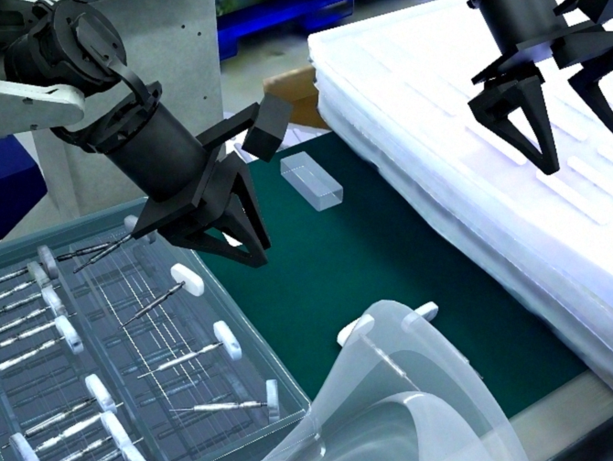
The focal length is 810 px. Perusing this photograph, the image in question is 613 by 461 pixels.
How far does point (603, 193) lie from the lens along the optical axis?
28.31 inches

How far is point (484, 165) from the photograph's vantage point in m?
0.76

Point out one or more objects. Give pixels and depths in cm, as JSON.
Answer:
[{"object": "rounded block", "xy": [50, 264], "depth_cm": 70.1}]

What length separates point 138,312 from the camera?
2.193 ft

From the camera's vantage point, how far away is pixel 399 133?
808mm

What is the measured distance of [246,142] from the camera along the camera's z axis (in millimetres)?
560

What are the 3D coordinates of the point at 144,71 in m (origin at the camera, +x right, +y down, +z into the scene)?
(-0.166, -0.162, 0.816)

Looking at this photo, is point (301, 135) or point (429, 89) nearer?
point (429, 89)

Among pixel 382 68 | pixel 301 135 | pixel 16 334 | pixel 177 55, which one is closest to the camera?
pixel 16 334

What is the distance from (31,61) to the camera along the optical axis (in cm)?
54.0

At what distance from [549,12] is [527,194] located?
160mm

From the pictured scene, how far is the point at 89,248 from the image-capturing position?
2.392ft

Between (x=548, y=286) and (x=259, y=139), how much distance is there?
0.973 ft

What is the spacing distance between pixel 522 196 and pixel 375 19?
34.2cm

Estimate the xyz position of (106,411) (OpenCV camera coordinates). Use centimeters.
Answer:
(-14.4, 13.1, 58.1)

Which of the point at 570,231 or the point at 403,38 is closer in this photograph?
the point at 570,231

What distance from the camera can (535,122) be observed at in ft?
2.06

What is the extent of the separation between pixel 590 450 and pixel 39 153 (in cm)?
68.0
